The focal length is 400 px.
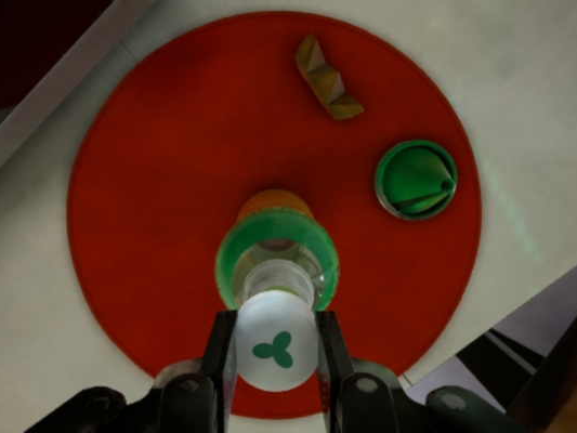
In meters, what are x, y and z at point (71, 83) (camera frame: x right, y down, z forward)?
(-0.170, -0.104, 0.308)

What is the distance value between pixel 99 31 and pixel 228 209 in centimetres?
16.9

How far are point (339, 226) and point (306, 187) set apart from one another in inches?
1.83

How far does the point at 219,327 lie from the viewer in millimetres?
126

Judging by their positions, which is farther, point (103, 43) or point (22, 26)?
point (103, 43)

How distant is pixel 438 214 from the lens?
0.369 metres

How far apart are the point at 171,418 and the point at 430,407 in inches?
2.22

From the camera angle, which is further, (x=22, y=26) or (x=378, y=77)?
(x=378, y=77)

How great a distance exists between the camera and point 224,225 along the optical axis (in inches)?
14.25

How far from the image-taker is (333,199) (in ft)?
1.189

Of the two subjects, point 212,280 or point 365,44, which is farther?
point 212,280

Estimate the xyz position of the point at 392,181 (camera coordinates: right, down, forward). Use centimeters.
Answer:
(8.8, -3.0, 34.5)

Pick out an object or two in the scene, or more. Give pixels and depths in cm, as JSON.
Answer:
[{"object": "green cone", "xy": [408, 185], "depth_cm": 32.5}, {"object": "small white bottle cap", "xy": [288, 340], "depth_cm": 13.0}]

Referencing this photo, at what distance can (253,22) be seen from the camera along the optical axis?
0.337m

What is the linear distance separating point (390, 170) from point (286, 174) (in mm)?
90

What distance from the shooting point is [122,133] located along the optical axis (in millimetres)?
347

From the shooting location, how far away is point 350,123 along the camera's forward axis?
35.4 cm

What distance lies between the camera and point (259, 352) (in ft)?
0.428
